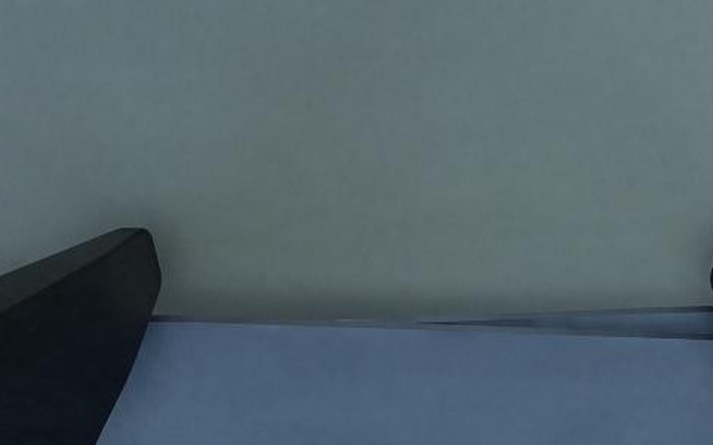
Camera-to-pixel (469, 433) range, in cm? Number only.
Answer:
9.4
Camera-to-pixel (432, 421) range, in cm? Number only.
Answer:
9.3
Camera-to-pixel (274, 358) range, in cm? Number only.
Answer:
8.9
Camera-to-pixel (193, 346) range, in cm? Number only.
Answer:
8.9
